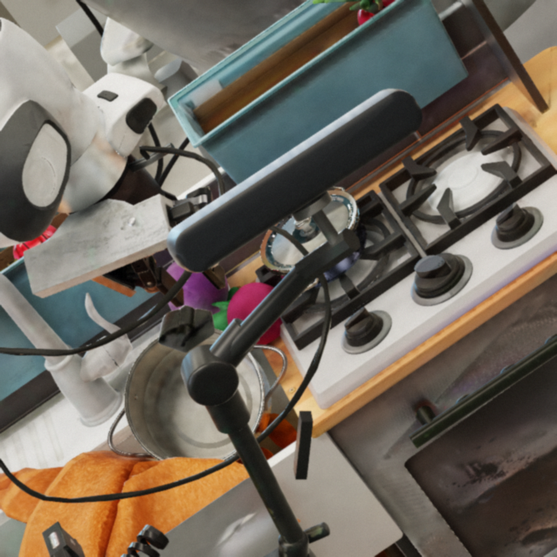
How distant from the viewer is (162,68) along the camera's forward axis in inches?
92.07

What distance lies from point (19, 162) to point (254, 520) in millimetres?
325

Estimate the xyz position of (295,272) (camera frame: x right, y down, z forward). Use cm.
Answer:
(1.1, -0.4, 131.0)

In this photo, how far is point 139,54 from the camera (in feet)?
7.566

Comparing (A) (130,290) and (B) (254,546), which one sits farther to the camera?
(A) (130,290)

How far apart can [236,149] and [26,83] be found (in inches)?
13.45

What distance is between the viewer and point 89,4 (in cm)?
215.3

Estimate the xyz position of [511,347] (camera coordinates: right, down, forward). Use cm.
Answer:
(20.5, 6.0, 185.7)

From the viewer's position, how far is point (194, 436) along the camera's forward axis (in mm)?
1950

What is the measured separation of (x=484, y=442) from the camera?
75.10 inches

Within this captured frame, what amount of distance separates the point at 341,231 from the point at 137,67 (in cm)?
108.0

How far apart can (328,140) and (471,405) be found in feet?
1.983

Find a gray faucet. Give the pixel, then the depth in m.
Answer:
(96, 393), 1.979 m

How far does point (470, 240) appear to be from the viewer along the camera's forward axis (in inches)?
73.45

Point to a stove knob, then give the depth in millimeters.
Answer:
[428,276], 1831 millimeters

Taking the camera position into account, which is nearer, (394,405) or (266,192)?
(266,192)

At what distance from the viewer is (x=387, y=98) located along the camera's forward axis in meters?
1.276

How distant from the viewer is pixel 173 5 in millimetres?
2109
